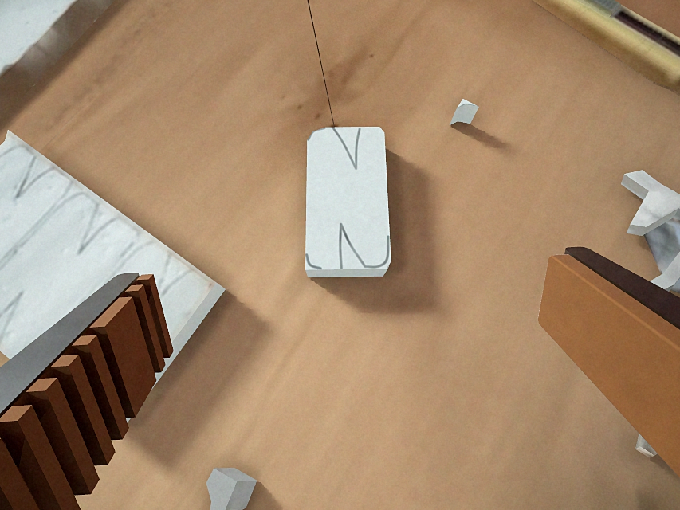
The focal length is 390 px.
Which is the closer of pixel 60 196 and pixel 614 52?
pixel 60 196

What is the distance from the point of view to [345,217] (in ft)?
0.51

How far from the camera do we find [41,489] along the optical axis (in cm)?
4.0

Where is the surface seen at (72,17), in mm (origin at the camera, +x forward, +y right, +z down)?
(188, -130, -115)

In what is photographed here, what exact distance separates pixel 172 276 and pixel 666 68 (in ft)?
0.77

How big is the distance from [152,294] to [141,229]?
0.10 meters

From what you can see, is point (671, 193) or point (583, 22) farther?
point (583, 22)

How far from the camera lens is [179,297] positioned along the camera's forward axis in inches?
5.73

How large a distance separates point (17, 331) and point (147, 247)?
53 mm

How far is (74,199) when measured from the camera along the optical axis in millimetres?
157

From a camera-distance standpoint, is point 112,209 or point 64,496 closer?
point 64,496

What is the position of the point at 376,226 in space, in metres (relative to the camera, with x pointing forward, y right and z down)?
(0.153, 0.014, -0.011)

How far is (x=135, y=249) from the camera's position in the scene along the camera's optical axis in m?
0.15

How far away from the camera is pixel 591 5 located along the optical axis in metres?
0.19

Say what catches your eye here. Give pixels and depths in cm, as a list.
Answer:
- yellow utility knife [634,38]: 18.3 cm
- small grey foam scrap [237,484]: 13.0 cm
- hooked foam offcut [675,205]: 15.6 cm

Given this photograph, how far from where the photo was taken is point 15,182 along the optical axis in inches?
6.28

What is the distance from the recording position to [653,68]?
0.18 metres

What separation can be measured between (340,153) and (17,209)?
0.13 m
